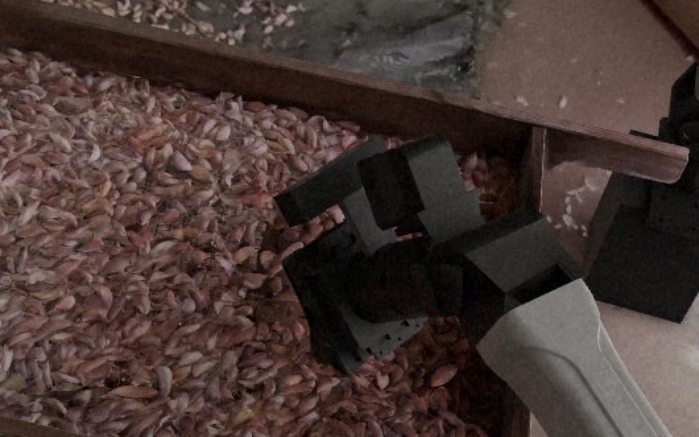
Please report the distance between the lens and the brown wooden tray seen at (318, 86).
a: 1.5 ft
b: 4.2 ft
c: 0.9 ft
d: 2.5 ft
b
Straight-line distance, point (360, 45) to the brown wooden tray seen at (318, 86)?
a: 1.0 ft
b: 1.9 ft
b
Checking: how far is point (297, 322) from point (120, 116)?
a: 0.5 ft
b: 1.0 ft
b
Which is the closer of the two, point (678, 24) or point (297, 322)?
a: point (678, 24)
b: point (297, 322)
b
